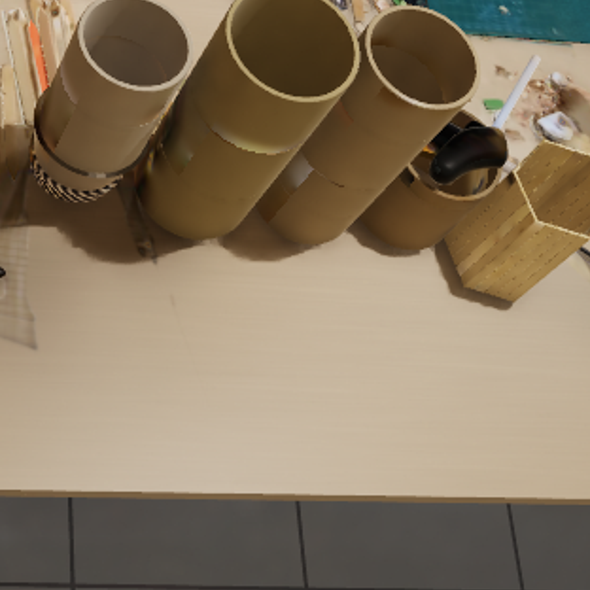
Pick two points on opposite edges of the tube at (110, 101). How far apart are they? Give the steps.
True span ≈ 7.8 cm
Edges: (56, 73), (156, 125)
Apparent span = √((156 − 56)² + (125 − 73)²) = 113 px
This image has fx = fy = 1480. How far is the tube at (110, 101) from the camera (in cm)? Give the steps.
Depth = focal length × true span / apparent span = 1480 × 7.8 / 113 = 102.2 cm
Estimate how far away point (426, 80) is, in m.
1.075
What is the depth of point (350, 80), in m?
0.977
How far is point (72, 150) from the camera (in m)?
1.047
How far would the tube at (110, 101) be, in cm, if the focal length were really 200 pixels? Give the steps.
Depth = focal length × true span / apparent span = 200 × 7.8 / 113 = 13.8 cm
